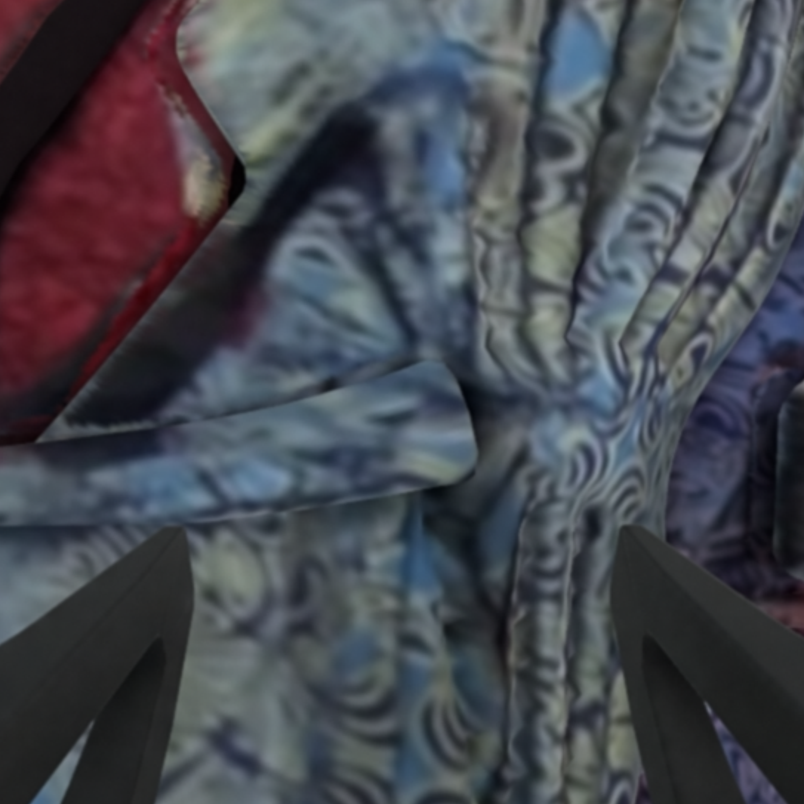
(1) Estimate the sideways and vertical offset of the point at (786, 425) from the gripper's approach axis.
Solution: 8.8cm right, then 2.0cm down
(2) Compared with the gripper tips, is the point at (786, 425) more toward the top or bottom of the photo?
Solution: top
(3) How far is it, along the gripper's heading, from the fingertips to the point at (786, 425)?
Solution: 6.3cm
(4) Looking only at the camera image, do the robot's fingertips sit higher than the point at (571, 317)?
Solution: no
